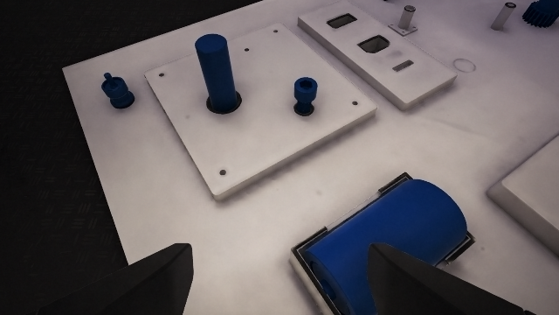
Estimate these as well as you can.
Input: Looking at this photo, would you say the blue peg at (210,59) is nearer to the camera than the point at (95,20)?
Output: Yes.
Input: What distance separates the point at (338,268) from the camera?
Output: Approximately 9.7 centimeters.
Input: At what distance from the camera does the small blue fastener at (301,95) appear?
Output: That's 15.6 centimeters.
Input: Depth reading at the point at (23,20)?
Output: Its depth is about 25.2 centimeters.
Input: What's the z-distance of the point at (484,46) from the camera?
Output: That's 21.8 centimeters.
